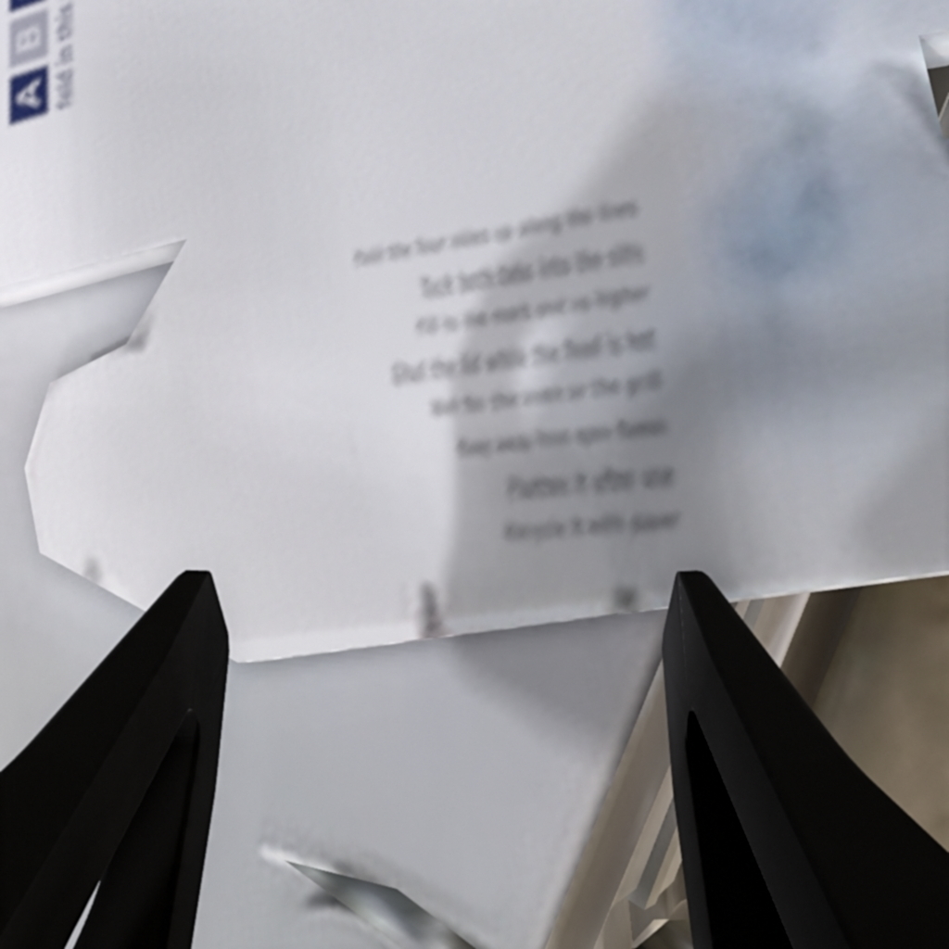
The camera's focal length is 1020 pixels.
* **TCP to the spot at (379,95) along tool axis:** 0.098 m
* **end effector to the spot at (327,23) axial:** 0.113 m
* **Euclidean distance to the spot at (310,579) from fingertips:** 0.053 m
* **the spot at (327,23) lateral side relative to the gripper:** Left
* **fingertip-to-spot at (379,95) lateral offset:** Left 0.013 m
